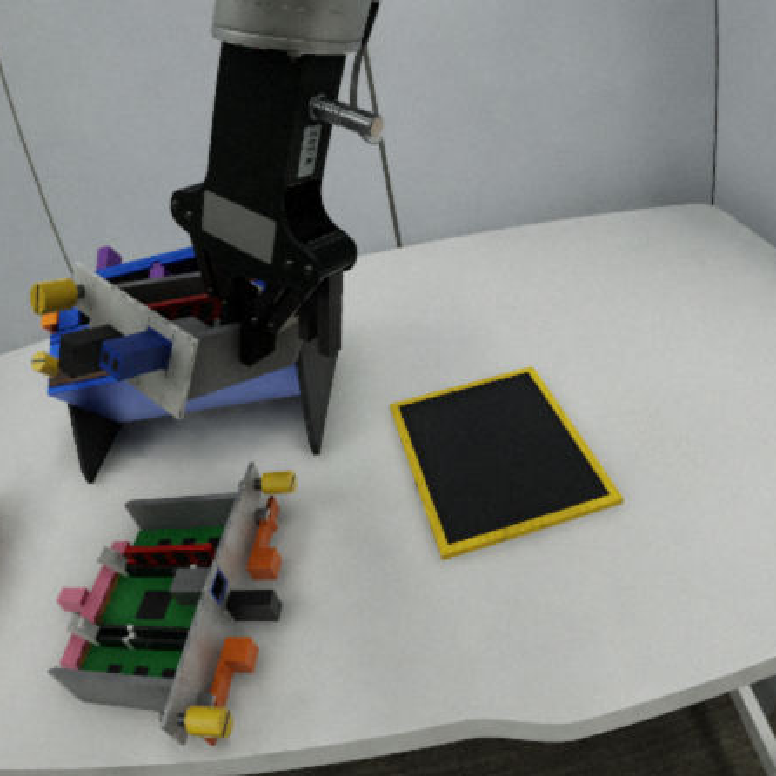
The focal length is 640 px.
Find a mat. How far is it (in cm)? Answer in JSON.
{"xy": [503, 467], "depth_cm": 41.3}
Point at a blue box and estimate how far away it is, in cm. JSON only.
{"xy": [94, 418], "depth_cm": 46.8}
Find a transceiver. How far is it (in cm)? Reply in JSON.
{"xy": [117, 361], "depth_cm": 22.5}
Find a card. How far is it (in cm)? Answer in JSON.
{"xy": [169, 627], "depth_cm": 32.3}
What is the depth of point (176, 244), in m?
0.68
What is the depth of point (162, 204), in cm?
64.2
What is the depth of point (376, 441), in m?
0.46
